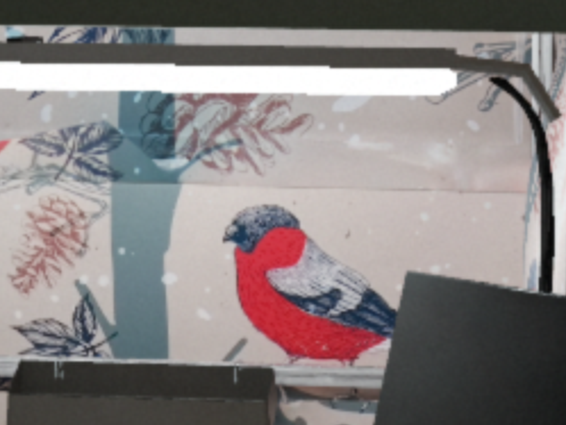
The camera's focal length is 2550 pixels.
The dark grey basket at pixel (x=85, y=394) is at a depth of 3.97 m.
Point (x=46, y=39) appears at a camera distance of 3.98 m.
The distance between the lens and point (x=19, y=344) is 4.03 m.
